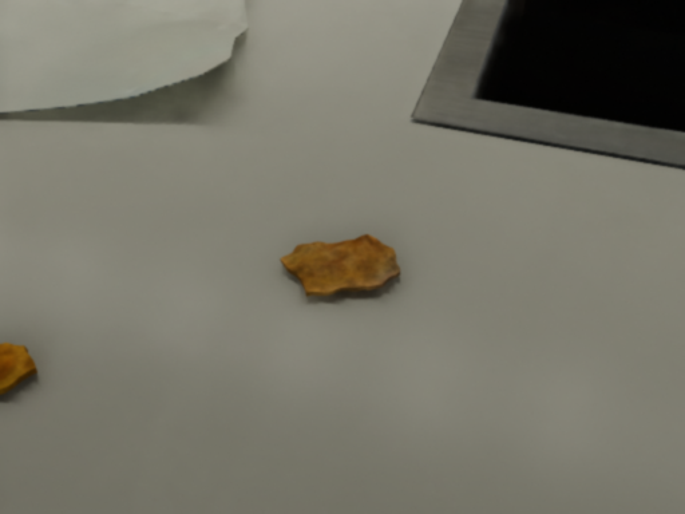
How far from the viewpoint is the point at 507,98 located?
0.758 m

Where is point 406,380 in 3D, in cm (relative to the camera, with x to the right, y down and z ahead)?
(1.5, 2.9, 16.8)

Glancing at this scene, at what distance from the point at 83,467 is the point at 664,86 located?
0.683 m

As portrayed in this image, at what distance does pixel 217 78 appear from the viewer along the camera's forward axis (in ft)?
0.844

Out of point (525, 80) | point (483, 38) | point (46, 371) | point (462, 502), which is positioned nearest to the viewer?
point (462, 502)

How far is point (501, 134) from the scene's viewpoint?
0.229m

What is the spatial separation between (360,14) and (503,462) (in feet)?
0.639

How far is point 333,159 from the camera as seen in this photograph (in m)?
0.224

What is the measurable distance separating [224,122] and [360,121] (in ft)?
0.148

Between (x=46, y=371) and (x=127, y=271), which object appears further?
(x=127, y=271)

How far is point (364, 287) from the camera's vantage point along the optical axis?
0.185 m

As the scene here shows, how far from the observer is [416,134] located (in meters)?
0.232

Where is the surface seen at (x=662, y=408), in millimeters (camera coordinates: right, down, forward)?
(71, 34, 161)

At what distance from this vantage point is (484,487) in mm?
149

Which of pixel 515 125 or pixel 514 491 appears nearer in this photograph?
pixel 514 491

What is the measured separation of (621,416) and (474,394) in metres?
0.032

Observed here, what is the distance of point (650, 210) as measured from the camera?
8.04 inches

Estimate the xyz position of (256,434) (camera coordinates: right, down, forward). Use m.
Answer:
(-0.019, 0.039, 0.159)

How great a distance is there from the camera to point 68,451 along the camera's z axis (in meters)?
0.158

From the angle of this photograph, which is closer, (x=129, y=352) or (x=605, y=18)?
(x=129, y=352)

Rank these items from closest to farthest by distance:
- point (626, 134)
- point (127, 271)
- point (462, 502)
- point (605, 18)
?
point (462, 502), point (127, 271), point (626, 134), point (605, 18)

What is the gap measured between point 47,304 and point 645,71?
2.132 ft

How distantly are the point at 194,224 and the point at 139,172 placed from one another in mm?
31
